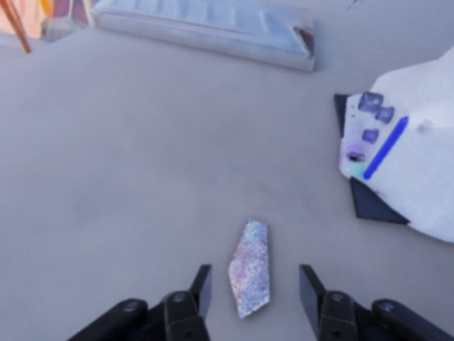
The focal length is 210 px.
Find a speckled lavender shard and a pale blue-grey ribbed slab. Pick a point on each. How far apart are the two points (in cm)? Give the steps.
Speckled lavender shard: at (244, 276), depth ≈ 16.8 cm
Pale blue-grey ribbed slab: at (205, 19), depth ≈ 46.5 cm
Gap in the image plane ≈ 41.3 cm
Depth gap = 46.5 − 16.8 = 29.7 cm
Distance = √(gap in the image plane² + depth gap²) = √(41.3² + 29.7²) = 50.9 cm
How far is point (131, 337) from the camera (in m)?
0.079
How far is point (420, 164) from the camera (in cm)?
17.3
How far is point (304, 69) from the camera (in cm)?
38.4
